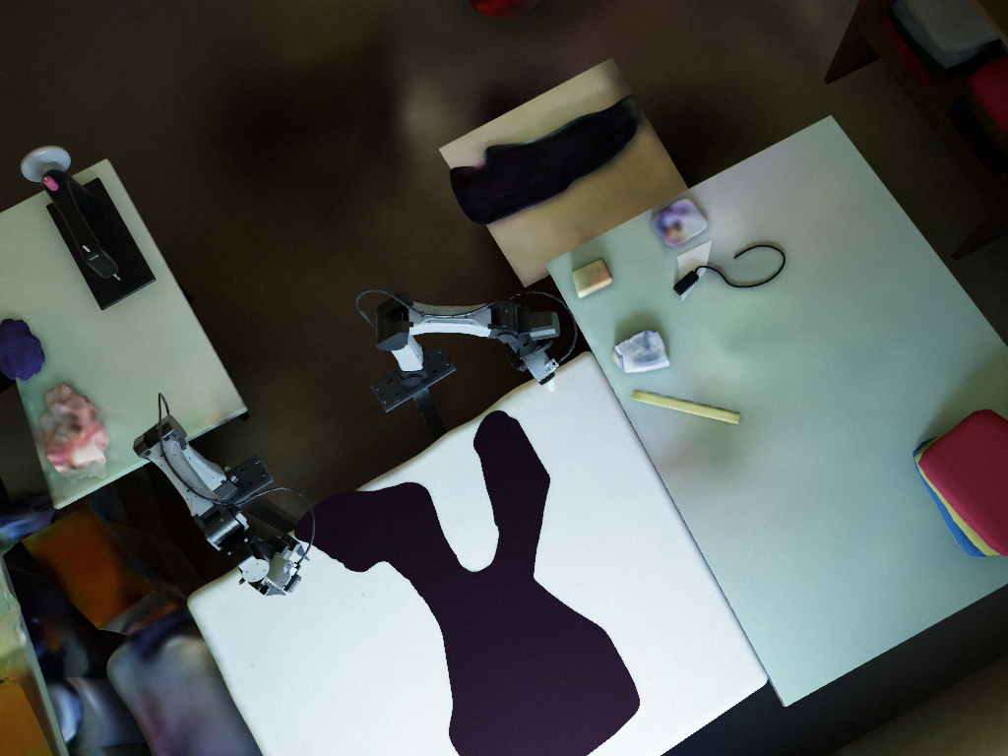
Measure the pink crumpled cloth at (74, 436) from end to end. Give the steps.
Physical span: about 27.1 cm
Opposite edges: (62, 381), (83, 476)
Span in the image = sqrt((83 - 62)^2 + (476 - 381)^2) = 97 px
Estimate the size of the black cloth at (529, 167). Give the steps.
Physical span: about 59.4 cm
Opposite edges: (456, 199), (641, 121)
Span in the image = sqrt((641 - 456)^2 + (199 - 121)^2) = 201 px
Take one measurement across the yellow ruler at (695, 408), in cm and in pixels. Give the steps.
Physical span: about 27.5 cm
Opposite edges: (632, 394), (739, 419)
Span in the image = sqrt((739 - 632)^2 + (419 - 394)^2) = 110 px
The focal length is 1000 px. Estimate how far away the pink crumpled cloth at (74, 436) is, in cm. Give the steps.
Depth = focal length * physical span / span in the image = 1000 * 27.1 / 97 = 279.4 cm
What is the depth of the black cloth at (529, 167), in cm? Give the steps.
Depth = focal length * physical span / span in the image = 1000 * 59.4 / 201 = 295.5 cm
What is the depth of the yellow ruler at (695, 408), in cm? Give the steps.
Depth = focal length * physical span / span in the image = 1000 * 27.5 / 110 = 250.0 cm
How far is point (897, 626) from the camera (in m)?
2.344
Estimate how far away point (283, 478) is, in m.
3.421
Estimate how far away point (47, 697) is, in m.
2.422
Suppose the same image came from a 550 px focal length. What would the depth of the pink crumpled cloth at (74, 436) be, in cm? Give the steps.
Depth = focal length * physical span / span in the image = 550 * 27.1 / 97 = 153.7 cm
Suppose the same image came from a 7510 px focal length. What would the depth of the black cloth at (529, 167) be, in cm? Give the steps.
Depth = focal length * physical span / span in the image = 7510 * 59.4 / 201 = 2219.4 cm
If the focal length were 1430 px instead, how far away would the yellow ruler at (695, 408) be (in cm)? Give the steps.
Depth = focal length * physical span / span in the image = 1430 * 27.5 / 110 = 357.5 cm
